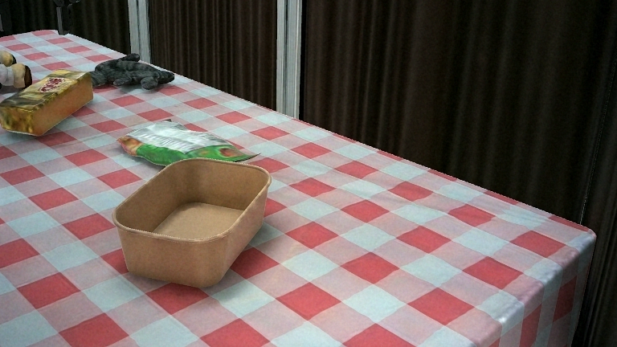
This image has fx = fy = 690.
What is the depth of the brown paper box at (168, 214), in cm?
66.6
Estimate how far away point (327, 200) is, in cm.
77.4
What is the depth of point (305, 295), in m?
0.607
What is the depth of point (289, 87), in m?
1.155
